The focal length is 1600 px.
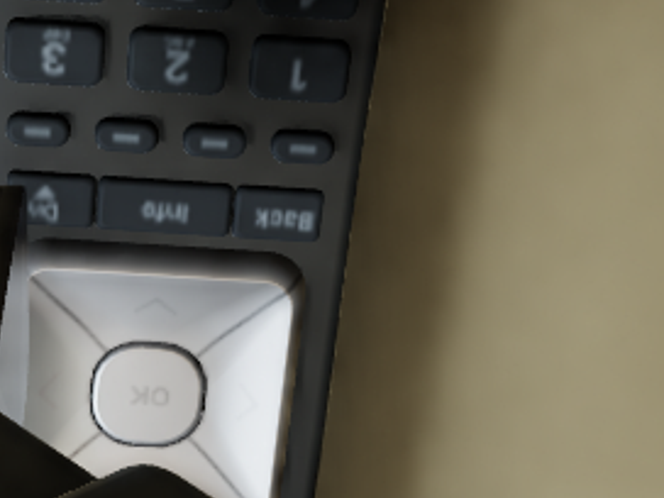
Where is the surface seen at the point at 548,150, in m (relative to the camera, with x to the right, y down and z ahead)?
(0.027, -0.013, 0.208)

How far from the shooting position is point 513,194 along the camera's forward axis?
0.688ft

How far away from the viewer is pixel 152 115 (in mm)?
173

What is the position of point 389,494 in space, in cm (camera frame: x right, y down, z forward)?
(0.8, 3.4, 22.7)

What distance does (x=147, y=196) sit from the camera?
6.95 inches

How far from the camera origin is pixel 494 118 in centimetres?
20.5

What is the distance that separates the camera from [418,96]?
0.665ft

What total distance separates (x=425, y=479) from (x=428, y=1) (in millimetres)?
69

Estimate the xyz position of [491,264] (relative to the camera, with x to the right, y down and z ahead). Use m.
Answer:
(0.021, 0.002, 0.214)

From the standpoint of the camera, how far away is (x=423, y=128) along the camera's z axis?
20.4cm

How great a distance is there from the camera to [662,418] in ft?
0.74

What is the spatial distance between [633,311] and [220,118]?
72 mm

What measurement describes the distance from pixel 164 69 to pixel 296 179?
0.02 meters

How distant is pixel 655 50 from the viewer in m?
0.20

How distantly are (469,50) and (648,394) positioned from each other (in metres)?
0.06

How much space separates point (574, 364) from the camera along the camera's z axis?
222 mm
